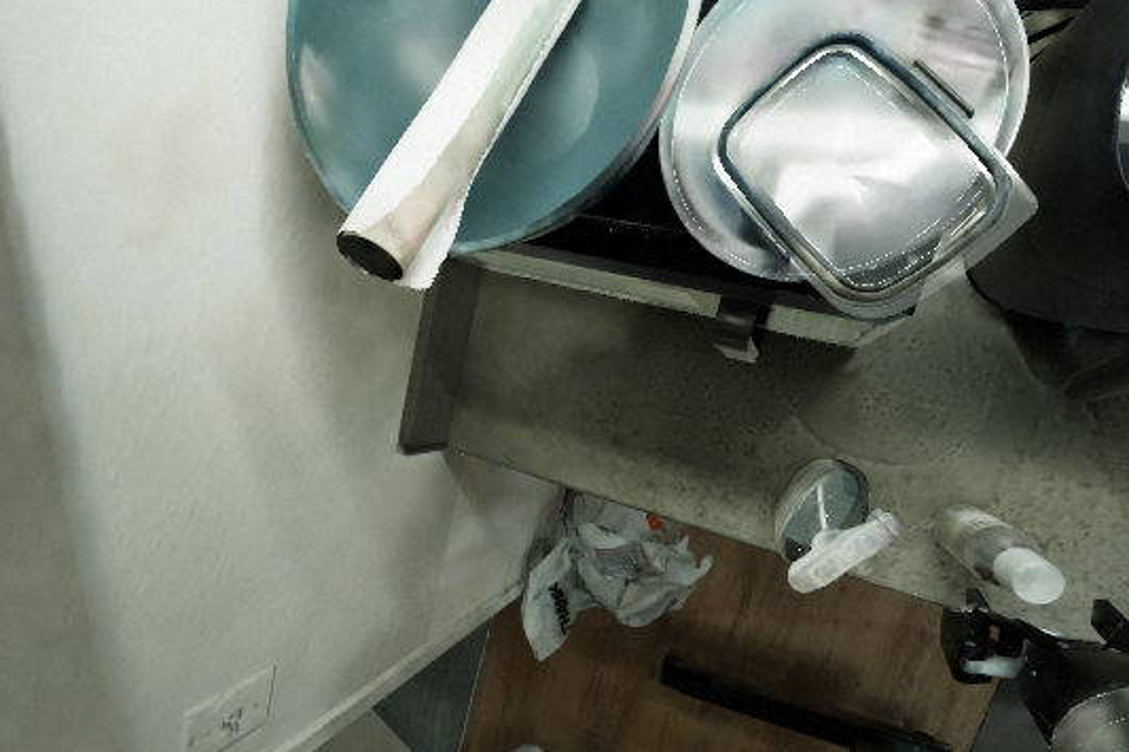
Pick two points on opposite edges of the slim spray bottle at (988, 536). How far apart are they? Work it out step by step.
Actual size ≈ 5.3 cm
Endpoints: (963, 565), (1003, 521)
Size in pixels = √((1003 - 963)² + (565 - 521)²) = 59 px
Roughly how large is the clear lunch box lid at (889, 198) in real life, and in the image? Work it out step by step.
Actual size ≈ 18.6 cm
Endpoints: (773, 68), (958, 275)
Size in pixels = √((958 - 773)² + (275 - 68)²) = 278 px
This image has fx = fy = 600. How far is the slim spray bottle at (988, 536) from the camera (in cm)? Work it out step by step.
Depth = focal length · actual size / size in pixels = 600 · 5.3 / 59 = 53.9 cm
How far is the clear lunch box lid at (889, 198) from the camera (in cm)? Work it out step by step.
Depth = focal length · actual size / size in pixels = 600 · 18.6 / 278 = 40.1 cm
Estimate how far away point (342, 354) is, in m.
0.650
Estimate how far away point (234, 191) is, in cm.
48.2
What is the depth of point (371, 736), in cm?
196.1
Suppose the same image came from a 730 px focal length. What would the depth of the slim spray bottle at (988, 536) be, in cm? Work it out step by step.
Depth = focal length · actual size / size in pixels = 730 · 5.3 / 59 = 65.6 cm
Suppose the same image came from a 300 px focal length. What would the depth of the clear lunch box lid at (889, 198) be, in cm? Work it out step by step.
Depth = focal length · actual size / size in pixels = 300 · 18.6 / 278 = 20.1 cm
